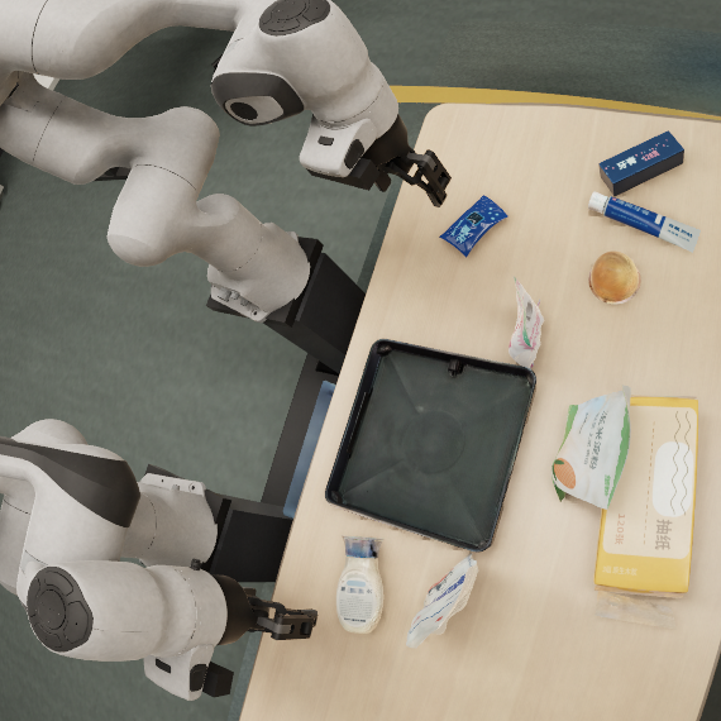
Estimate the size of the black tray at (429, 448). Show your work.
True size ≈ 28.3 cm
Opposite edges: (405, 529), (458, 352)
Size in pixels = √((458 - 405)² + (529 - 352)²) = 185 px
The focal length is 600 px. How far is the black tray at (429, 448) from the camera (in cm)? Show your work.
Distance = focal length · true size / size in pixels = 600 · 28.3 / 185 = 91.8 cm
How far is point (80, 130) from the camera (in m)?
0.677
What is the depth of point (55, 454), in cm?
47.0
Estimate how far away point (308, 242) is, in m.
1.096
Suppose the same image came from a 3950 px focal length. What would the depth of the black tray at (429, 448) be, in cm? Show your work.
Distance = focal length · true size / size in pixels = 3950 · 28.3 / 185 = 604.2 cm
